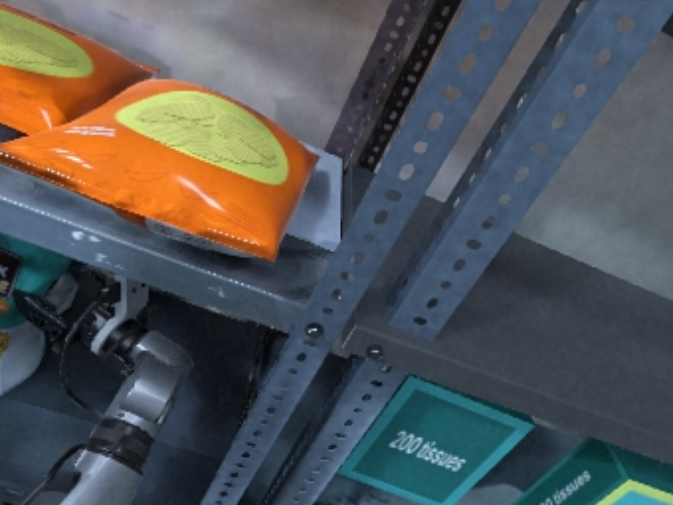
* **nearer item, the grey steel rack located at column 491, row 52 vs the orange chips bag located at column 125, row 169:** the grey steel rack
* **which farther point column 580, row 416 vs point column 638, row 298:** point column 638, row 298
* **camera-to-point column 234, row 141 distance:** 39 cm
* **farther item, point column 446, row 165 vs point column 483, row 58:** point column 446, row 165
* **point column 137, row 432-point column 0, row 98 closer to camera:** point column 0, row 98
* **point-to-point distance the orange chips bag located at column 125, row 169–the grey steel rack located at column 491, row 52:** 26 cm
